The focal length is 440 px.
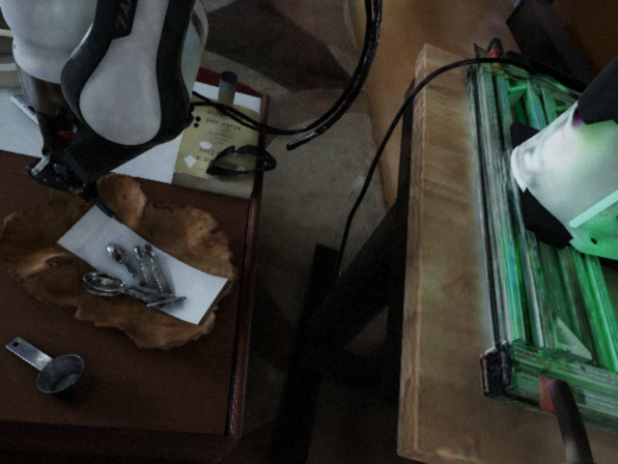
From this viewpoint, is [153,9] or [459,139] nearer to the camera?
[153,9]

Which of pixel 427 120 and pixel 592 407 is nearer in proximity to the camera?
pixel 592 407

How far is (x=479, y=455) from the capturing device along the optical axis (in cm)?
34.1

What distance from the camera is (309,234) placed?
131.7 centimetres

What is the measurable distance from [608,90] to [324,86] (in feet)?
4.796

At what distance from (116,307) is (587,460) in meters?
0.546

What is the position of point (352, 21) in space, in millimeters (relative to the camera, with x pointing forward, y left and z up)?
(2200, -219, 1049)

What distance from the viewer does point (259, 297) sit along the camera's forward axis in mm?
1149

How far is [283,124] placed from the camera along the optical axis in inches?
61.60

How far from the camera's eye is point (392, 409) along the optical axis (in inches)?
42.72

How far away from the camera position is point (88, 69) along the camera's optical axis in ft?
1.066

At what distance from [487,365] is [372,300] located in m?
0.301

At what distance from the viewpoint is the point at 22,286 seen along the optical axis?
0.598m

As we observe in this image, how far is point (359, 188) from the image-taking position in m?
1.497

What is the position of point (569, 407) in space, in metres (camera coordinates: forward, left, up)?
(0.317, -0.187, -0.126)

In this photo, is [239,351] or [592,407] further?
[239,351]

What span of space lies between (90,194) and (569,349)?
59.9 cm
